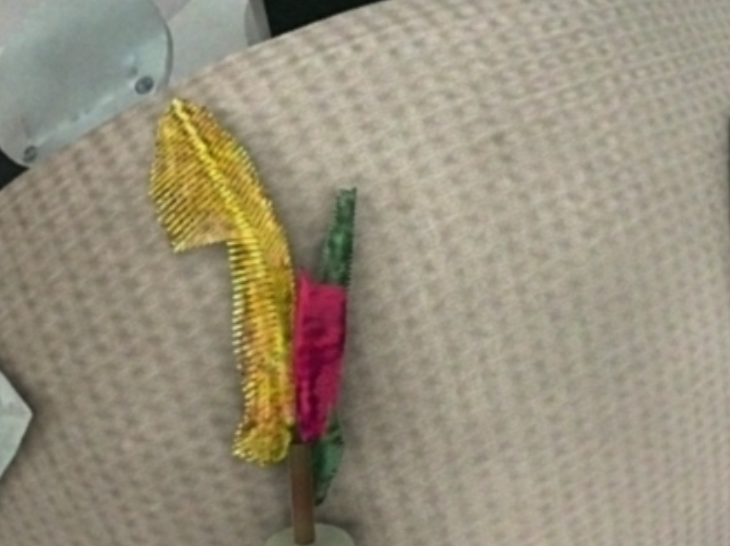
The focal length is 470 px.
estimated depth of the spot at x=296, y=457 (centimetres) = 14.9
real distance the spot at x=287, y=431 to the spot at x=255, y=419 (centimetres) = 1.2
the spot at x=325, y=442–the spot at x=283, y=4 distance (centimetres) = 30.0
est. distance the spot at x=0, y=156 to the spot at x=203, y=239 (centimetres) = 51.6
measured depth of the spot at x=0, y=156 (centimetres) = 45.5
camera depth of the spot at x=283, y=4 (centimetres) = 30.3
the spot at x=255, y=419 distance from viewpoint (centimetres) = 15.4
